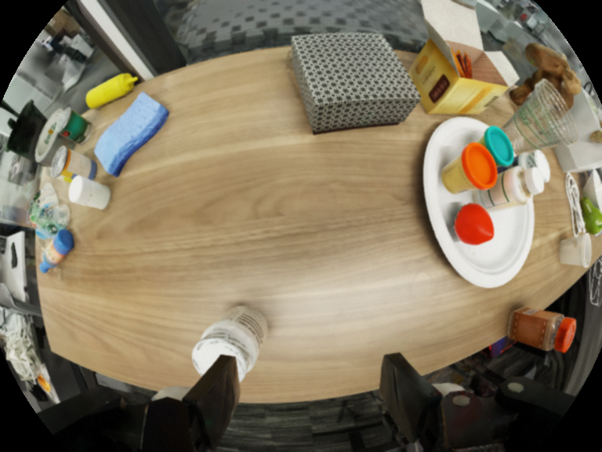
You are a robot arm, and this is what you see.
The blue bottle near 61,241 and the red-lidded spice jar near 521,323 sit about 65 centimetres from each other.
In terms of distance to the camera, between the patterned box near 340,87 and the blue sponge near 118,149 the larger belongs to the blue sponge.
The distance from the patterned box near 340,87 to the blue sponge near 118,149 is 27 centimetres.
Relative to the camera, the green can near 81,126 sits at a depth of 21 centimetres.
The blue bottle near 61,241 has a depth from the camera of 19 centimetres.
Measured point to point, the green can near 81,126 and the spot at 397,326 are 52 centimetres apart.
Measured from the camera, the red-lidded spice jar near 521,323 is 18 centimetres away.
The distance from the camera to the spot at 162,346 is 20 centimetres.
